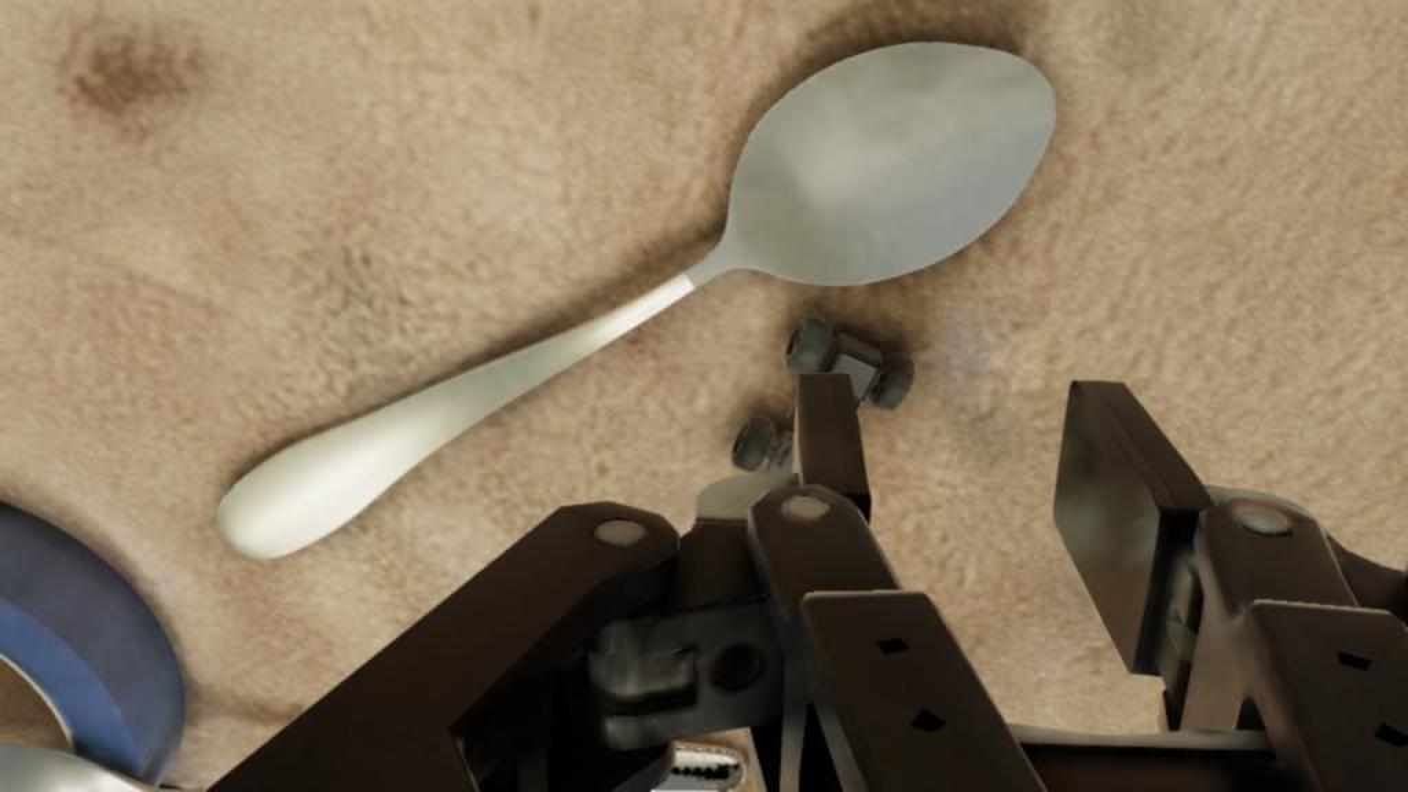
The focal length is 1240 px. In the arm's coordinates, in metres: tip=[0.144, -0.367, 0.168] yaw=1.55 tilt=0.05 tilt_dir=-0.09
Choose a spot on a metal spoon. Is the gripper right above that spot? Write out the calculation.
Metal spoon: pixel (836, 173)
Spot straight below the gripper: (887, 244)
Offset right in the picture ≈ -0.011 m
Offset up in the picture ≈ 0.013 m
Picture right, in the arm's axes = (cos(yaw), sin(yaw)) = (cos(1.55), sin(1.55)) = (0.021, 1.000)
Picture up, in the arm's axes = (-sin(yaw), cos(yaw)) = (-1.000, 0.021)
Move = offset right * picture right + offset up * picture up = -0.011 * (0.021, 1.000) + 0.013 * (-1.000, 0.021) = (-0.013, -0.011) m
New position = tip + move = (0.144, -0.367) + (-0.013, -0.011) = (0.131, -0.378) m
Length of the move = sqrt((-0.013)^2 + (-0.011)^2) = 0.017 m
Lined up (within 0.02 m)? 0.017 < 0.02, so yes
